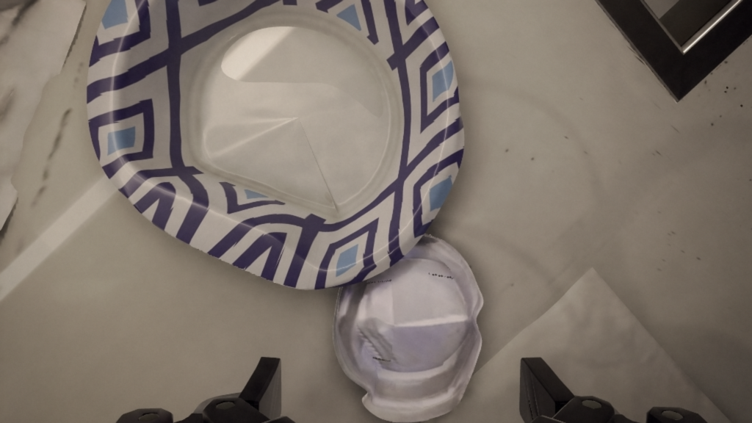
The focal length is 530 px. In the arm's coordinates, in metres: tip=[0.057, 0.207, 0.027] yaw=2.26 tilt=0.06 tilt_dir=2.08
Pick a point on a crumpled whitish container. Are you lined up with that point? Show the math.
Crumpled whitish container: pixel (447, 338)
Spot straight below the gripper: (389, 330)
Gap right in the picture ≈ 0.028 m
Gap up in the picture ≈ -0.006 m
Picture right, in the arm's axes = (cos(yaw), sin(yaw)) = (cos(2.26), sin(2.26)) = (-0.636, 0.772)
Picture up, in the arm's axes = (-sin(yaw), cos(yaw)) = (-0.772, -0.636)
Move = gap right · picture right + gap up · picture up = 0.028 · (-0.636, 0.772) + (-0.006) · (-0.772, -0.636) = (-0.013, 0.025) m
Goal = tip + move = (0.057, 0.207) + (-0.013, 0.025) = (0.044, 0.232) m
Length of the move = √((-0.013)² + 0.025²) = 0.028 m
Lined up (within 0.02 m)? 0.028 ≥ 0.02, so no
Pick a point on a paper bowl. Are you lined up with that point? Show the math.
Paper bowl: pixel (167, 78)
Spot straight below the gripper: (389, 330)
Gap right in the picture ≈ -0.097 m
Gap up in the picture ≈ 0.114 m
Picture right, in the arm's axes = (cos(yaw), sin(yaw)) = (cos(2.26), sin(2.26)) = (-0.636, 0.772)
Picture up, in the arm's axes = (-sin(yaw), cos(yaw)) = (-0.772, -0.636)
Move = gap right · picture right + gap up · picture up = -0.097 · (-0.636, 0.772) + 0.114 · (-0.772, -0.636) = (-0.026, -0.147) m
Goal = tip + move = (0.057, 0.207) + (-0.026, -0.147) = (0.031, 0.060) m
Length of the move = √((-0.026)² + (-0.147)²) = 0.149 m
Lined up (within 0.02 m)? 0.149 ≥ 0.02, so no
